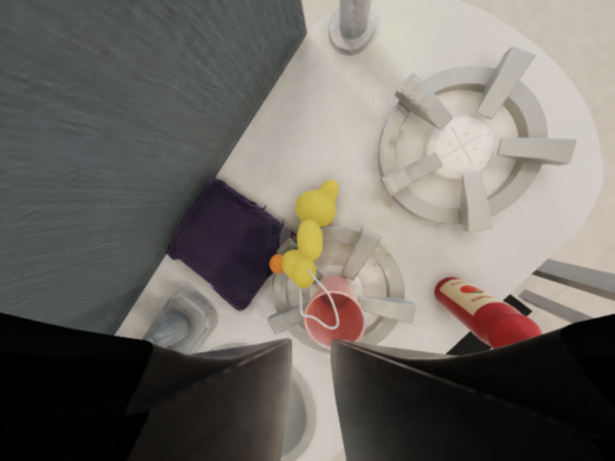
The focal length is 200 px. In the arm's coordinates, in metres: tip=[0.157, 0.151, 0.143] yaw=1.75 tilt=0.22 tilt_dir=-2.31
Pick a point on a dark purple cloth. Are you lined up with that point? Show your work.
Dark purple cloth: at (236, 243)
Spot straight below the gripper: (320, 294)
Gap right in the picture ~ -0.092 m
Gap up in the picture ~ 0.025 m
Picture right, in the arm's axes = (cos(yaw), sin(yaw)) = (cos(1.75), sin(1.75)) = (-0.178, 0.984)
Picture up, in the arm's axes = (-sin(yaw), cos(yaw)) = (-0.984, -0.178)
Move = gap right * picture right + gap up * picture up = -0.092 * (-0.178, 0.984) + 0.025 * (-0.984, -0.178) = (-0.008, -0.095) m
New position = tip + move = (0.157, 0.151) + (-0.008, -0.095) = (0.149, 0.056) m
Length of the move = sqrt((-0.008)**2 + (-0.095)**2) = 0.095 m
Lined up (within 0.02 m)? 0.095 >= 0.02, so no
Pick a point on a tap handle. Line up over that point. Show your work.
Tap handle: at (166, 328)
Spot straight below the gripper: (320, 294)
Gap right in the picture ~ -0.152 m
Gap up in the picture ~ -0.056 m
Picture right, in the arm's axes = (cos(yaw), sin(yaw)) = (cos(1.75), sin(1.75)) = (-0.178, 0.984)
Picture up, in the arm's axes = (-sin(yaw), cos(yaw)) = (-0.984, -0.178)
Move = gap right * picture right + gap up * picture up = -0.152 * (-0.178, 0.984) + (-0.056) * (-0.984, -0.178) = (0.082, -0.140) m
New position = tip + move = (0.157, 0.151) + (0.082, -0.140) = (0.239, 0.011) m
Length of the move = sqrt(0.082**2 + (-0.140)**2) = 0.162 m
Already lined up (within 0.02 m)? 0.162 >= 0.02, so no
